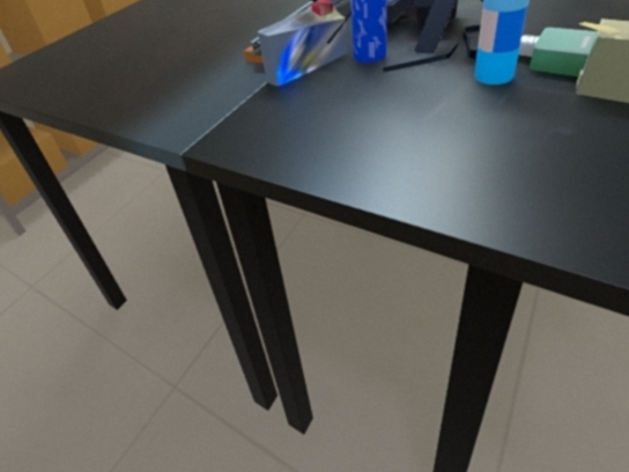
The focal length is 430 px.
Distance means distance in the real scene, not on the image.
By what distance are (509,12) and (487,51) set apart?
0.045 meters

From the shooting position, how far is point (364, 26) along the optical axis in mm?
540

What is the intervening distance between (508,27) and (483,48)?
0.032 meters

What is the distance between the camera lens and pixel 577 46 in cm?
48.5

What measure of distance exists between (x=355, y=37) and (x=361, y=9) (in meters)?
0.040

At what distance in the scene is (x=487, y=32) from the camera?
0.467 metres

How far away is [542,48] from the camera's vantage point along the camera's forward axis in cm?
49.5

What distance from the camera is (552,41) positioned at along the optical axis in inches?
19.74

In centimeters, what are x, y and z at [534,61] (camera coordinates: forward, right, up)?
(50.9, 24.4, 19.9)

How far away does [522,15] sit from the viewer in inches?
17.68

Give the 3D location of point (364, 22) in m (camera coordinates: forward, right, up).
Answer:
(0.537, 0.065, 0.275)

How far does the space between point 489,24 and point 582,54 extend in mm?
101

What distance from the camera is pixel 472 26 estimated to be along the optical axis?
0.599 m

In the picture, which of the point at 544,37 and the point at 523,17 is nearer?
the point at 523,17

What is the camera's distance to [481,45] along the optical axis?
482mm
